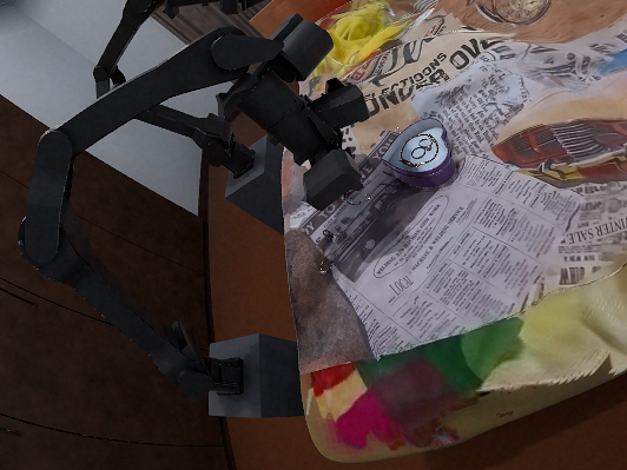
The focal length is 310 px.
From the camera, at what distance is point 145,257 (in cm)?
143.7

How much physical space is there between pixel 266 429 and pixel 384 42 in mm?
1442

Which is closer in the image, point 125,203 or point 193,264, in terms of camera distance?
point 125,203

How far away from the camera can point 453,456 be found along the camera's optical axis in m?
0.641

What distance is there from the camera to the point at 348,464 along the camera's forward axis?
2.681 feet

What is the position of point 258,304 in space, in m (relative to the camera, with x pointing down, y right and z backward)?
(0.330, -0.261, -1.411)

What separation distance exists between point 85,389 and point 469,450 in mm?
1274

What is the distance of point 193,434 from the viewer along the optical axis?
3.407 feet

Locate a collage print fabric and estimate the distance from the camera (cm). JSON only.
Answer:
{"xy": [360, 30], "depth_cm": 81.3}

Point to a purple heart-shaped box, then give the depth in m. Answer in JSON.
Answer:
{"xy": [437, 177], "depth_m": 0.368}

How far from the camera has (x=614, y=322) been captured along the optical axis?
214mm

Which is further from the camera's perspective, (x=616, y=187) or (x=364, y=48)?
(x=364, y=48)

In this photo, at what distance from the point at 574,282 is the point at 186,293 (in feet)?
5.368

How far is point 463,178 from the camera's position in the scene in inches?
14.25

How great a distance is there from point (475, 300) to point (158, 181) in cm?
209.5

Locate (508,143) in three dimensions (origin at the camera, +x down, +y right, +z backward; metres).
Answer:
(-0.121, 0.258, -0.334)

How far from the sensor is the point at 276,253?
1.476 metres

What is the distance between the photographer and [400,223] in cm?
39.0

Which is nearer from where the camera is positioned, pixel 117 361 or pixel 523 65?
pixel 523 65
